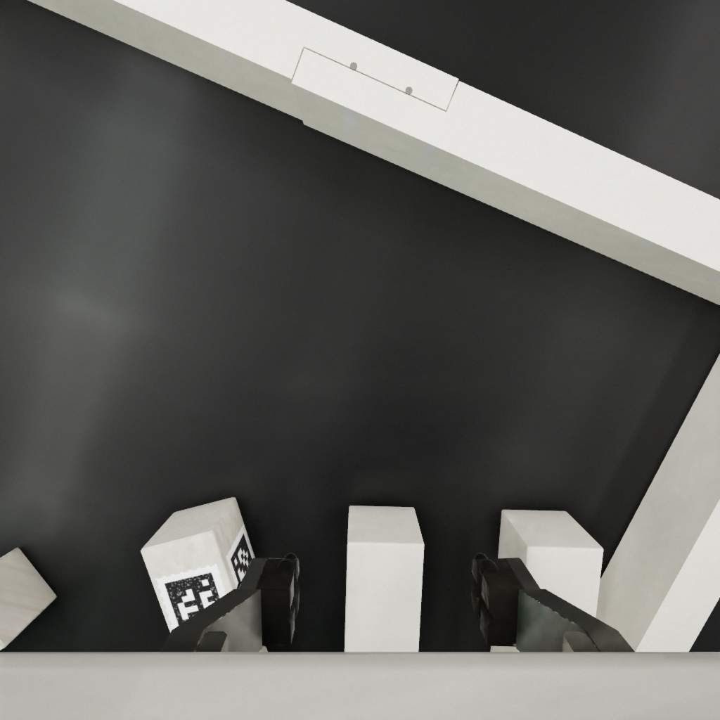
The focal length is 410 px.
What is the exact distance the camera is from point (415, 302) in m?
0.179

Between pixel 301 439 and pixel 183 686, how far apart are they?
11.4 cm

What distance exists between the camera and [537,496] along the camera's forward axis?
190mm

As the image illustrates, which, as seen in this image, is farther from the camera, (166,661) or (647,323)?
(647,323)

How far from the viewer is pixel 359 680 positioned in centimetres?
7.6

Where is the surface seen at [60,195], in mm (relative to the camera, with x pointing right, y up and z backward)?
(-125, 69, -172)

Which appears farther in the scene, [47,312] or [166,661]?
[47,312]

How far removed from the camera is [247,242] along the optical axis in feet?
0.574

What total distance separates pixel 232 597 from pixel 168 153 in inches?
6.55

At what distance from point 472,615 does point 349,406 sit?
0.118 meters

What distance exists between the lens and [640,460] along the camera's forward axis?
0.618 feet

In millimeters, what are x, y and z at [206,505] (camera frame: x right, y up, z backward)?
(-70, -66, -187)

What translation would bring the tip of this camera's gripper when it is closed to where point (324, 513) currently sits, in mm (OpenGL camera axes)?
(-25, 0, -57)

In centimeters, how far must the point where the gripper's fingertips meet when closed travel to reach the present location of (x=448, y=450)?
6.9

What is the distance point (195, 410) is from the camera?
0.184m

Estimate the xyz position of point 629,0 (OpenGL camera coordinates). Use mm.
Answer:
(107, 142, -163)

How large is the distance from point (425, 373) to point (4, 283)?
0.185m

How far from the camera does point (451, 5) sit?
0.163 metres

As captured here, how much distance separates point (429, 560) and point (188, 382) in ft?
0.454

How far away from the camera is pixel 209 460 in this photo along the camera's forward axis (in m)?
0.187

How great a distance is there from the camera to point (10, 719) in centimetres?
6.9

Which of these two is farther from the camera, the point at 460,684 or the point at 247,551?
the point at 247,551

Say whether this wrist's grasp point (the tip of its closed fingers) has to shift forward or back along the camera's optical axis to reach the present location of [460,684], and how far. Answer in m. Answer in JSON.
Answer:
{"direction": "back", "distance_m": 0.059}

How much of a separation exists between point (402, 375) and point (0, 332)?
17.6cm

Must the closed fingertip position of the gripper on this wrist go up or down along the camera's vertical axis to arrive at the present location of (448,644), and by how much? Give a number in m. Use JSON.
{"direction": "down", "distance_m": 0.067}
